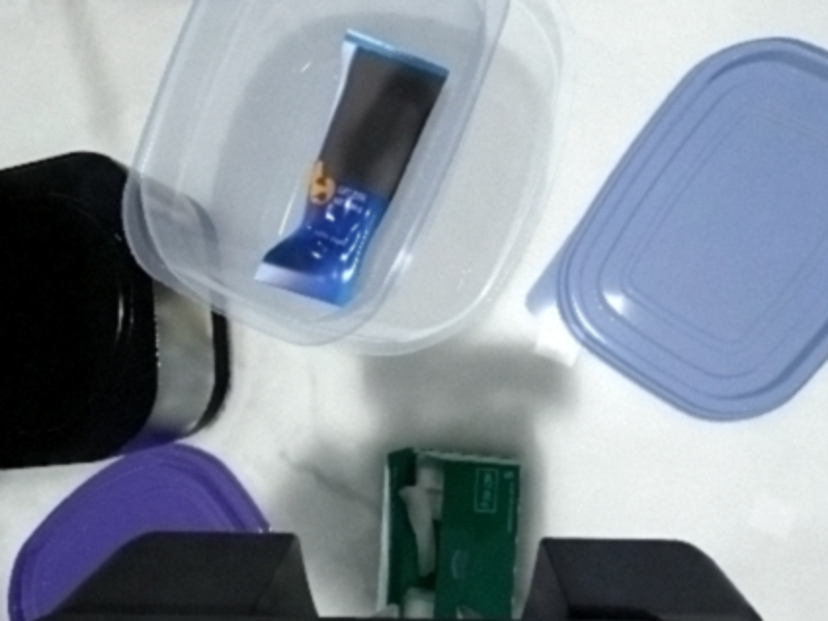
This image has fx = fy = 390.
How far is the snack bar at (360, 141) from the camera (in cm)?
18.3
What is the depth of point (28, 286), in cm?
18.1
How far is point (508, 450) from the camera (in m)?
0.187
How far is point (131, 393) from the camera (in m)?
0.170
